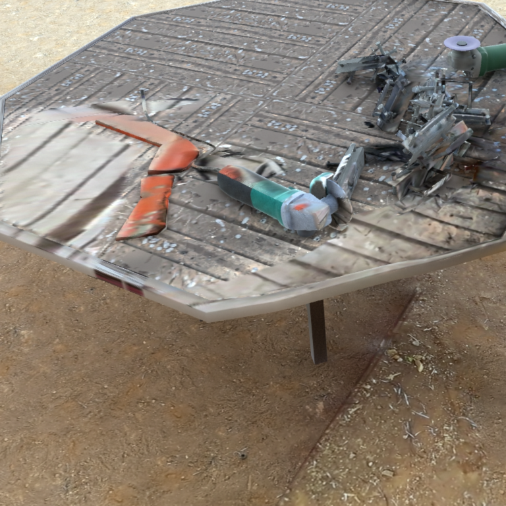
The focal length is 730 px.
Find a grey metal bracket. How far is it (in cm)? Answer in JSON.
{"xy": [401, 98], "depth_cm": 175.2}
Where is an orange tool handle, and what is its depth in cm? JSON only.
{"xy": [180, 159], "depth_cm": 171.1}
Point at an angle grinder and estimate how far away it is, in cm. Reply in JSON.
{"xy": [321, 197], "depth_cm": 144.6}
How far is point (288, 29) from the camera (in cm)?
225.3
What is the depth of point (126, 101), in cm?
200.3
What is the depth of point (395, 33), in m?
2.157
